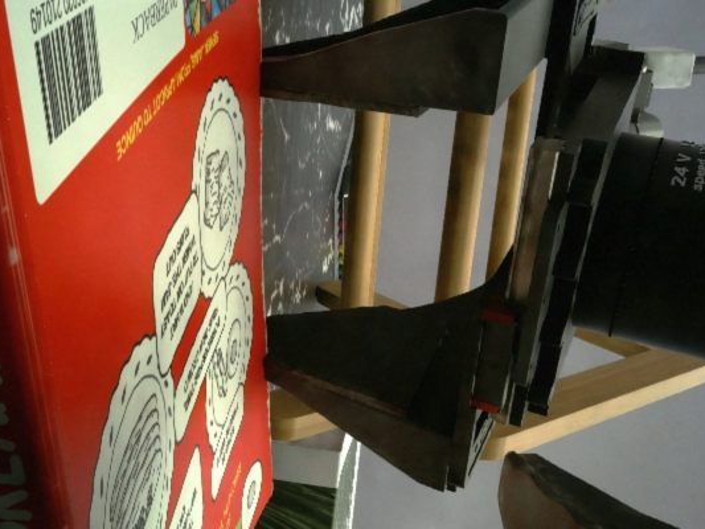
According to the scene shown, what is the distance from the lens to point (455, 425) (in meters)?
0.217

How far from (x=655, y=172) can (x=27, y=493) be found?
0.550 feet

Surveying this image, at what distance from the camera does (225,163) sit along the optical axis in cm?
17.7

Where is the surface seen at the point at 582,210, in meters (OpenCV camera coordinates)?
(0.055, -0.013, 0.192)

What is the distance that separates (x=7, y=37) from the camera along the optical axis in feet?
0.232

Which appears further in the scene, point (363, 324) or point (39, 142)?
point (363, 324)

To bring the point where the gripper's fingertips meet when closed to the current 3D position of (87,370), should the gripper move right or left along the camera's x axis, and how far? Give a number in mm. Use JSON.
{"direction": "left", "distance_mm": 20}

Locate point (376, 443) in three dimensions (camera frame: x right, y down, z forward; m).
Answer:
(0.007, 0.052, 0.231)

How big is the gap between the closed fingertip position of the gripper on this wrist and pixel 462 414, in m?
0.088

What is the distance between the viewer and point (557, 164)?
0.594 feet

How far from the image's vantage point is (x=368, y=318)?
259 millimetres

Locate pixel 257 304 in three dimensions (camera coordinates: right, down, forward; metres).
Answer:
(-0.027, 0.011, 0.223)

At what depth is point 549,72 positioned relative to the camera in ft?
0.708

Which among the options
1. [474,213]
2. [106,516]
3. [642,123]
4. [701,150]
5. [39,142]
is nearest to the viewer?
[39,142]

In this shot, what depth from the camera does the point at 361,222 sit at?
0.404m

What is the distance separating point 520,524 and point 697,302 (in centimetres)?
9.2

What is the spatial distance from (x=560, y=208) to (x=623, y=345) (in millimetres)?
333

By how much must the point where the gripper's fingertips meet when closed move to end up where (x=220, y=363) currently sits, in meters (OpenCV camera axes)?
(-0.018, -0.009, 0.051)

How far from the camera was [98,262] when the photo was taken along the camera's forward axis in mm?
100

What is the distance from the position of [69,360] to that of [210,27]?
8.6cm

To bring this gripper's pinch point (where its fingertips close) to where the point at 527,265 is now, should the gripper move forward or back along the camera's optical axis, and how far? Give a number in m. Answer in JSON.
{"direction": "forward", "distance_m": 0.056}

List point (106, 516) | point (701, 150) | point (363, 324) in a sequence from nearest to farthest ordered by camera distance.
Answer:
1. point (106, 516)
2. point (701, 150)
3. point (363, 324)

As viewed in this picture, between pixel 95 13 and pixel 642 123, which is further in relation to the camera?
pixel 642 123

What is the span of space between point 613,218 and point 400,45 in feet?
0.232

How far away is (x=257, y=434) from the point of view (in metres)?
0.241

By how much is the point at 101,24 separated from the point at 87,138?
14 mm

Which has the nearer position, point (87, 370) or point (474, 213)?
point (87, 370)
